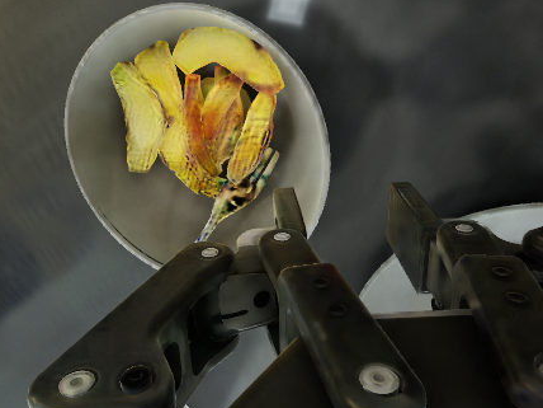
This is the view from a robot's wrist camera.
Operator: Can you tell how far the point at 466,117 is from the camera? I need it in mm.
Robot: In this image, the depth of the point at 466,117 is roughly 255 millimeters.
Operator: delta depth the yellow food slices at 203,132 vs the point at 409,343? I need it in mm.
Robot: Measured from the camera, the yellow food slices at 203,132 sit behind the point at 409,343 by 180 millimeters.
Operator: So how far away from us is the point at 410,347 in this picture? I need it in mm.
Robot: In this image, the depth of the point at 410,347 is roughly 88 millimeters.
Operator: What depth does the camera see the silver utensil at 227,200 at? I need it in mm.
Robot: The picture puts the silver utensil at 227,200 at a depth of 271 millimeters.
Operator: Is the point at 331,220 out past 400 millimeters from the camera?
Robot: no
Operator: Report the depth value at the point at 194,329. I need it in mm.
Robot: The point at 194,329 has a depth from the camera of 127 millimeters.
